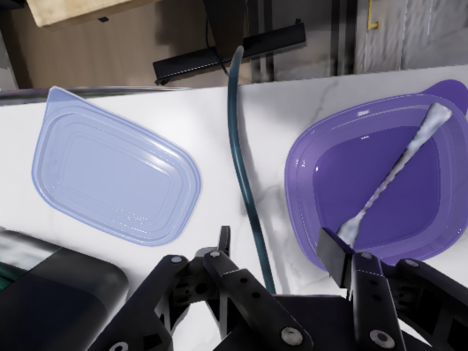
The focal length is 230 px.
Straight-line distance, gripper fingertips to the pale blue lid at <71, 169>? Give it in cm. 20.3 centimetres
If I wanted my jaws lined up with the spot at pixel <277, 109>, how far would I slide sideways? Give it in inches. 0.5 inches to the right
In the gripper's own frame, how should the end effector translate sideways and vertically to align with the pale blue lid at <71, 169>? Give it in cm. 18.6 centimetres to the left / 3.5 centimetres up
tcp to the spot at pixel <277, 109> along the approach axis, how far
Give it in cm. 7.0 centimetres
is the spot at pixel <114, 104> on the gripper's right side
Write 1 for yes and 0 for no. 0
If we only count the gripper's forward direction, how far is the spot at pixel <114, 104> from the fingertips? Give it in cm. 7.3 centimetres
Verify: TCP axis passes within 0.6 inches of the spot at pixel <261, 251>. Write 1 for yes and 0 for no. 0
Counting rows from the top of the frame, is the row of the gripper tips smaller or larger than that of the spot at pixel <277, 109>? larger
